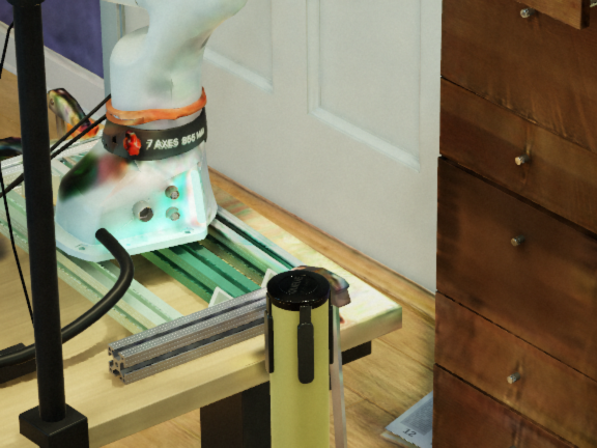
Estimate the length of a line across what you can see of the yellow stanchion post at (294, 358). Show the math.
Actual size ~ 7.3 cm
Endpoints: (265, 358), (333, 358)
Apparent size = 333 - 265 = 68 px
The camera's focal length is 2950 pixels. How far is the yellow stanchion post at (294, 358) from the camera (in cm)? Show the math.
Depth = focal length * actual size / apparent size = 2950 * 7.3 / 68 = 316.7 cm
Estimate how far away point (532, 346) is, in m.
4.165
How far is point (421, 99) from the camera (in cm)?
485.2
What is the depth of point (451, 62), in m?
4.088
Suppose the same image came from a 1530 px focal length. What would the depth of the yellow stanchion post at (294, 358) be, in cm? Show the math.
Depth = focal length * actual size / apparent size = 1530 * 7.3 / 68 = 164.2 cm
